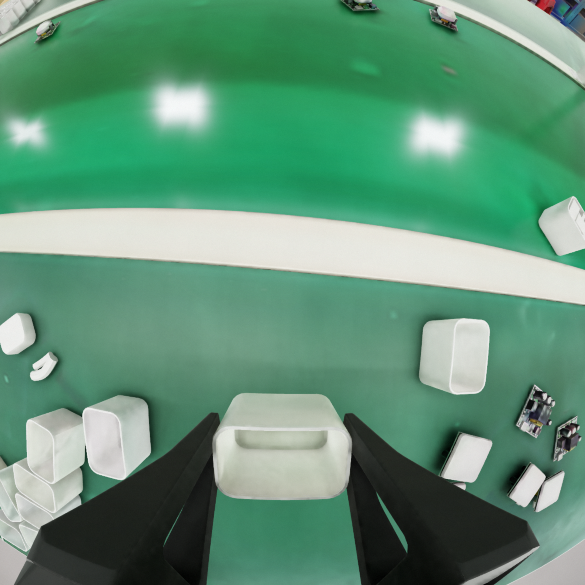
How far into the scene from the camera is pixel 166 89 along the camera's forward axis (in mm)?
212

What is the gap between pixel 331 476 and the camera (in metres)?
0.10

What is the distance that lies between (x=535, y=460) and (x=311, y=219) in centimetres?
30.8

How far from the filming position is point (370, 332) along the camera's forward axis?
0.637 feet

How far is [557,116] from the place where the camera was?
0.799ft

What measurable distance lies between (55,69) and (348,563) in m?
0.62

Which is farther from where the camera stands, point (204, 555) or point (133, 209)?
point (133, 209)

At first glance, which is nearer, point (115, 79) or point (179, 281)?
point (179, 281)

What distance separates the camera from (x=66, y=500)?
0.456 ft

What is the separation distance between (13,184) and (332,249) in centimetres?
32.0

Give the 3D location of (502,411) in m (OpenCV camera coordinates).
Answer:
(0.176, 0.100, 0.192)

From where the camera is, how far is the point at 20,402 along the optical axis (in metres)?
0.17

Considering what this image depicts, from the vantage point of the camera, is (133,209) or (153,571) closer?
(153,571)

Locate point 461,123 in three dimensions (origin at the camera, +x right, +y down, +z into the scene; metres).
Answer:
(0.163, -0.164, 0.223)

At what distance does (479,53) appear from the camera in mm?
246

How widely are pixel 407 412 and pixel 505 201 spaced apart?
0.671 feet

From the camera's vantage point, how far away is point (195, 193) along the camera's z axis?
0.20 metres
